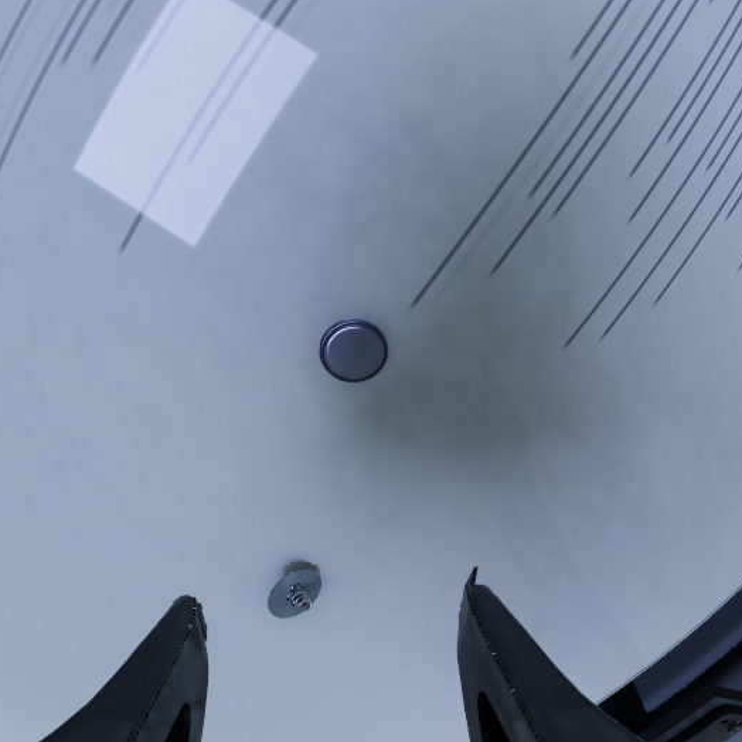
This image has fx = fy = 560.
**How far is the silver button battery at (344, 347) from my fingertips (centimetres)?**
Approximately 8.0 cm

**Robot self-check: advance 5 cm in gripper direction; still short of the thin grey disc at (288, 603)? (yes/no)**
Yes

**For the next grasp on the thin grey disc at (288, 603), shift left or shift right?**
Left

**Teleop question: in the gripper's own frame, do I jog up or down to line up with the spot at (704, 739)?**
Down

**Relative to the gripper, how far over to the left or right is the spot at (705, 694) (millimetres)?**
Right: 256 mm

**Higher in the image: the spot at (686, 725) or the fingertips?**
The fingertips

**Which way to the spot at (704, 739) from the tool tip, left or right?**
Right

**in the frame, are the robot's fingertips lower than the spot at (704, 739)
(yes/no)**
No

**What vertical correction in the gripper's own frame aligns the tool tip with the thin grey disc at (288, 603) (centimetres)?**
Down: 8.6 cm

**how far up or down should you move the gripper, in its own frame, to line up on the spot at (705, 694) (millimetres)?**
Down: 262 mm

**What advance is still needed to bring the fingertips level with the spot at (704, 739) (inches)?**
Approximately 2.1 in

